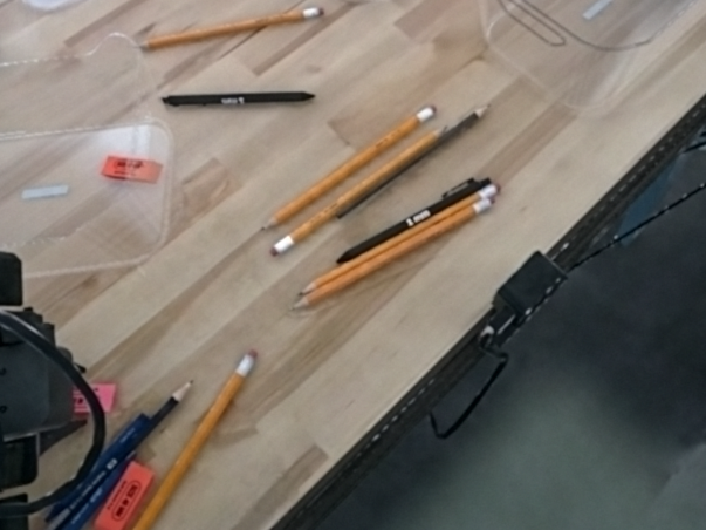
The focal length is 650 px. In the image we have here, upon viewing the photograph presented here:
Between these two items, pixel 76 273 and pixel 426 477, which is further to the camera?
pixel 426 477

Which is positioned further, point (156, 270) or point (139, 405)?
point (156, 270)

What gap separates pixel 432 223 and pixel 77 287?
29.3 cm

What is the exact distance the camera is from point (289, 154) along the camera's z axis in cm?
58.7

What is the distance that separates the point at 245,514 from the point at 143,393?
4.72 inches

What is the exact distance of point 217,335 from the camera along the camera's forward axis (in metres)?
0.535

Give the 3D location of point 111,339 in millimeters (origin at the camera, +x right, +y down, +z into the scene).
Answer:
(-183, 54, 547)

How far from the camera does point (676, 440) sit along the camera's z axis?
123.7 cm

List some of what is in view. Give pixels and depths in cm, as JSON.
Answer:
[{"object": "black pen", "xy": [204, 99], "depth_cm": 61.2}]

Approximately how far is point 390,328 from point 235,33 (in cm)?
34.3

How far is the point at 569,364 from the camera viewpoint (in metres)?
1.322

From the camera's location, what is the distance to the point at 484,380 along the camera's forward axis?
1.338 metres

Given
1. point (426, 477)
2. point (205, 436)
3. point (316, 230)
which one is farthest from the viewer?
point (426, 477)

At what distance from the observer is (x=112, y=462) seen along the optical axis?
0.504 metres

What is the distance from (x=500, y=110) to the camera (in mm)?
572

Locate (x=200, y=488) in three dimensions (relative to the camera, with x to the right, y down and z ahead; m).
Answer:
(-0.102, 0.153, 0.495)

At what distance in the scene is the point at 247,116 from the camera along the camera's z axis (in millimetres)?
609

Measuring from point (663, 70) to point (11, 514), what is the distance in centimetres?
57.6
